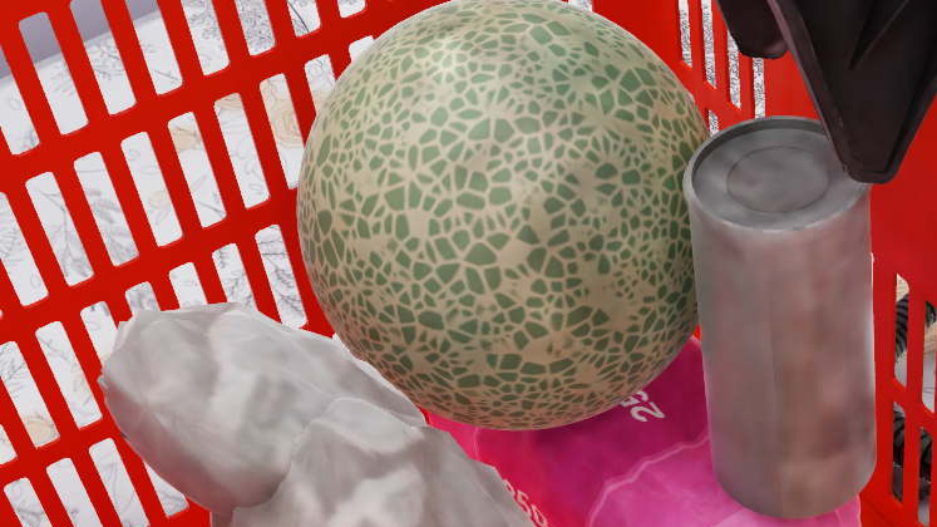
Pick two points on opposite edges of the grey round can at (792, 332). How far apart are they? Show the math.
Physical span ~ 12.1 cm
Endpoints: (770, 116), (812, 516)
Span in the image = sqrt((812 - 770)**2 + (516 - 116)**2) = 402 px
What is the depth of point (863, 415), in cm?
73.2
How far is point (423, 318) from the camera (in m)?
0.711
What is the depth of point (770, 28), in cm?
69.4
